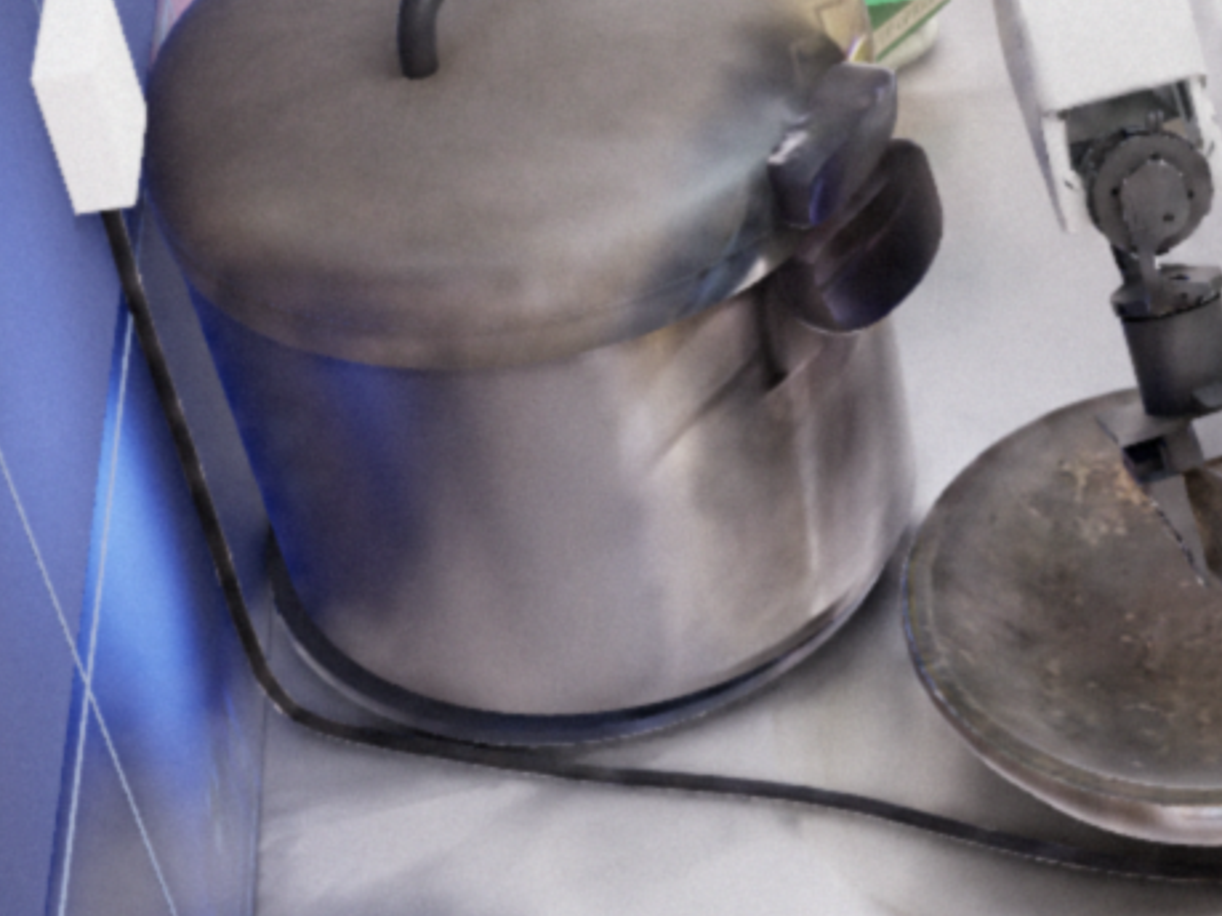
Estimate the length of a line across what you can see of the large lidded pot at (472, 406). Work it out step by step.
Physical span ~ 41.2 cm
Edge pixels: (226, 397), (934, 176)
Apparent span = sqrt((934 - 226)**2 + (397 - 176)**2) = 742 px
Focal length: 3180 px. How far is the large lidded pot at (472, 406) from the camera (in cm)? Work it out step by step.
Distance from the camera = focal length * physical span / apparent span = 3180 * 41.2 / 742 = 176.6 cm
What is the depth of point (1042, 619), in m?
1.836
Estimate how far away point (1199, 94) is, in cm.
167.6
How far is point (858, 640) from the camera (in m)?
1.912
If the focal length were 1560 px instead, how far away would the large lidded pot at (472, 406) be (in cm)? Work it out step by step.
Distance from the camera = focal length * physical span / apparent span = 1560 * 41.2 / 742 = 86.6 cm
